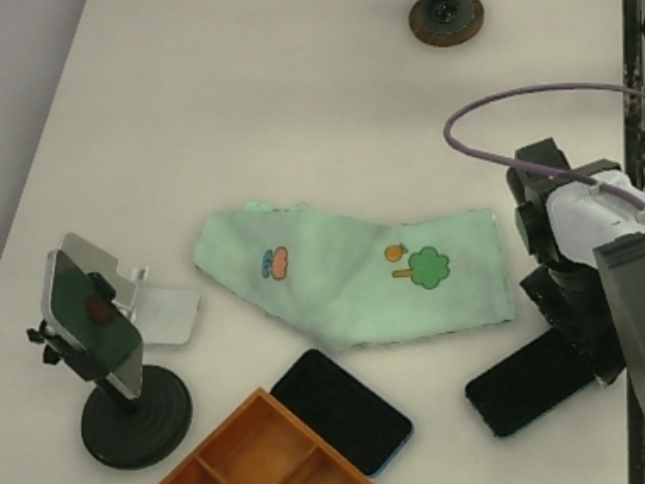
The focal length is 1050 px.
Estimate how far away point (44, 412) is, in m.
1.087
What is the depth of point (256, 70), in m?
1.294
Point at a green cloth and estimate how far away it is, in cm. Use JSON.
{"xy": [435, 258], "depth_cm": 112.1}
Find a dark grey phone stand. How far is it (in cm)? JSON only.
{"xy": [449, 24], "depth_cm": 128.2}
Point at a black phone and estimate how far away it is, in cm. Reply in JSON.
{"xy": [512, 405], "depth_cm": 102.5}
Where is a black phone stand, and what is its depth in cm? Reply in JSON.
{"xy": [163, 395], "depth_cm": 105.9}
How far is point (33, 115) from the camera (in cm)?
131.7
